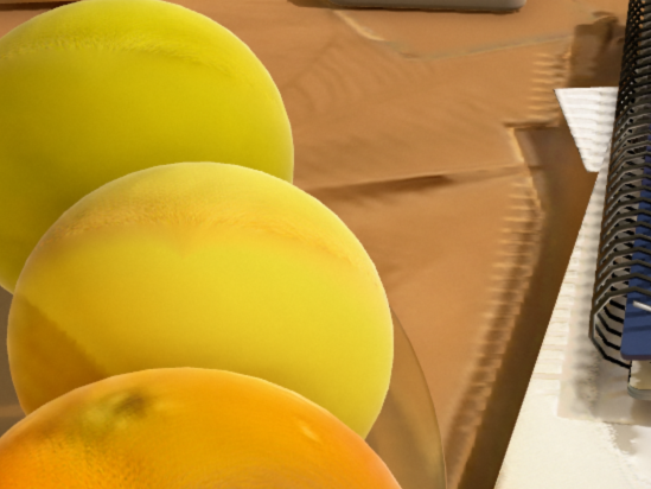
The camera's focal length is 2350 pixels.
Tell me how far into the scene the spot at column 129, row 419 sits, measured from the camera.
=> The image puts the spot at column 129, row 419 at a depth of 37.2 cm.
Check whether the spot at column 584, row 72 lies at a greater depth than the spot at column 119, row 195. True or false?
=> True
Please report the distance between the lens and the spot at column 425, row 1.
=> In camera coordinates, the spot at column 425, row 1 has a depth of 70.6 cm.
How far apart, point to point, are the spot at column 129, row 419 and the spot at column 119, row 195?
=> Straight-line distance, the spot at column 129, row 419 to the spot at column 119, row 195: 8.0 cm.
